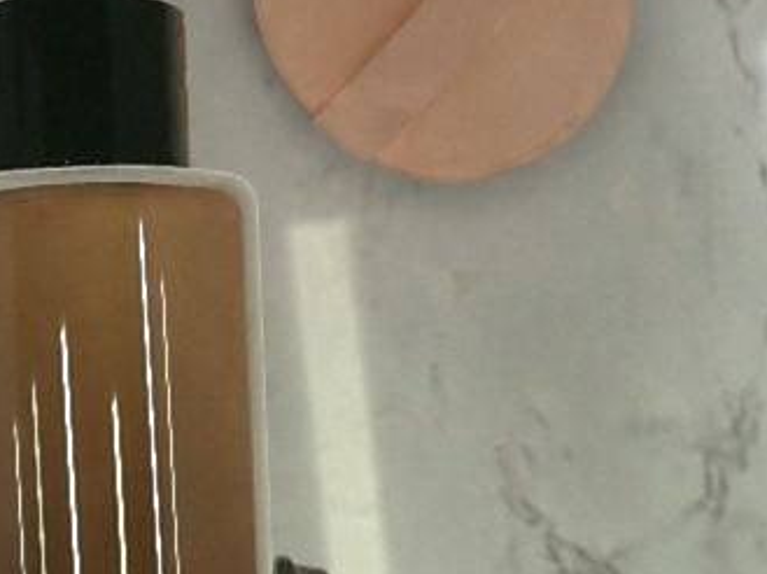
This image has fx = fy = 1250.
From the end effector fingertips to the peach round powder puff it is 4.2in.
